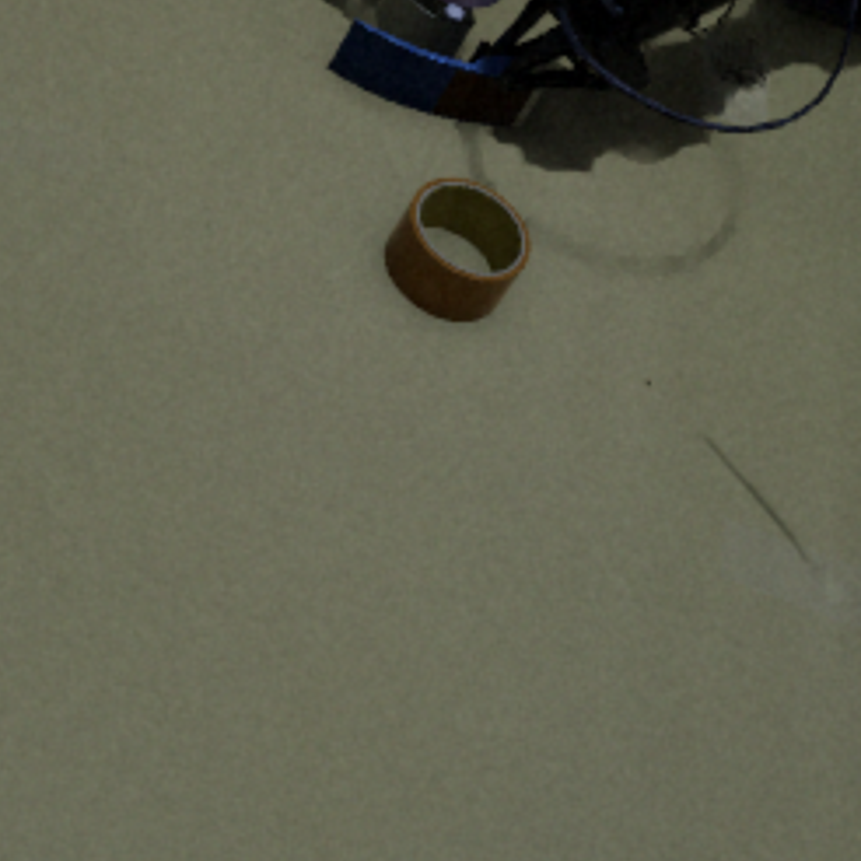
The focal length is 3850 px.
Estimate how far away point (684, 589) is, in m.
2.59
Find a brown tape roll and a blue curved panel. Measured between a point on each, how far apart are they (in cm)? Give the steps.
Brown tape roll: at (484, 208), depth ≈ 269.7 cm
Blue curved panel: at (383, 54), depth ≈ 275.1 cm
Gap in the image plane ≈ 13.1 cm
Depth gap = 275.1 - 269.7 = 5.4 cm
Straight-line distance = √(gap in the image plane² + depth gap²) = √(13.1² + 5.4²) = 14.2 cm
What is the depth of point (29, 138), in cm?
262.6
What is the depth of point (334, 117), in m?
2.75
